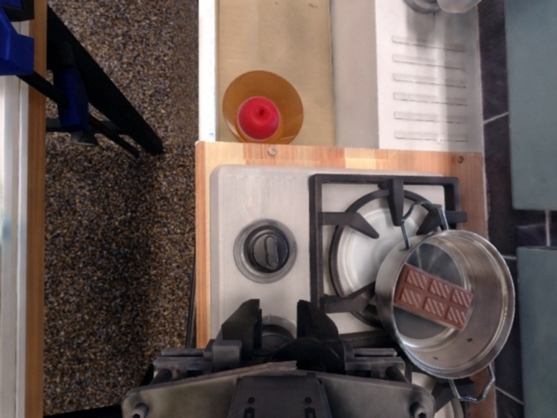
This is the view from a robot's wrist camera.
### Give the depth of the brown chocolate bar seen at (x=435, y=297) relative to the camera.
18.5 cm

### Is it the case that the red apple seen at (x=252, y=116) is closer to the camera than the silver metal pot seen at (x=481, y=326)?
No

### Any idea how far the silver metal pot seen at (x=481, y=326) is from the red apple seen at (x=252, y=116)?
26.4 cm

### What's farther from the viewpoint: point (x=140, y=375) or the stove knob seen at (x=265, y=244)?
Point (x=140, y=375)

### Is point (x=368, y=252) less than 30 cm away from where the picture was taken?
Yes

